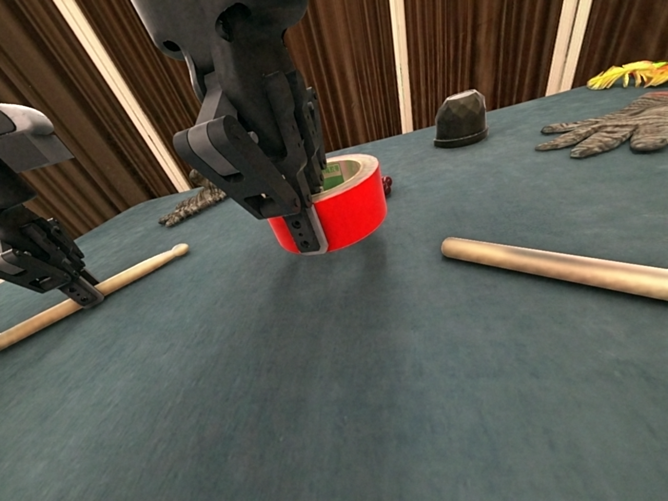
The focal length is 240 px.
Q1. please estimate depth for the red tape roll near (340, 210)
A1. roughly 16.6 centimeters

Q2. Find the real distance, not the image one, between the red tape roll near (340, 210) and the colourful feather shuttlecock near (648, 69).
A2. roughly 60.7 centimeters

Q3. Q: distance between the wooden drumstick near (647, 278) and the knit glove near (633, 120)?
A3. roughly 27.8 centimeters

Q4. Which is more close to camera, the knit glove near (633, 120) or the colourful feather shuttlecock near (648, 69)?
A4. the knit glove

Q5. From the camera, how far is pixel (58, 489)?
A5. roughly 13.6 centimeters

